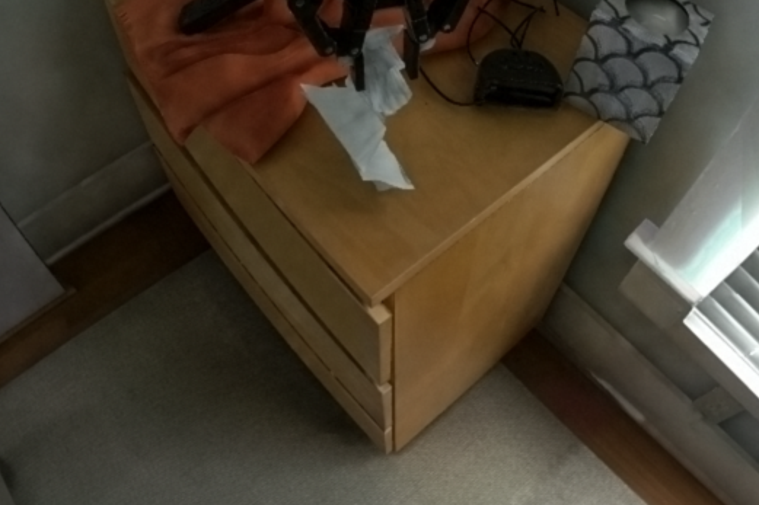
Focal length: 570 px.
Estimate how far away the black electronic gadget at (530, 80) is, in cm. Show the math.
Real size ≈ 9.6 cm
Edge pixels: (474, 76), (563, 83)
Apparent size = √((563 - 474)² + (83 - 76)²) = 89 px
Depth = focal length × real size / apparent size = 570 × 9.6 / 89 = 61.5 cm
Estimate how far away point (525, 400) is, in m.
1.196
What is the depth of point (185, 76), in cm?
57.2
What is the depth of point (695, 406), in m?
1.036
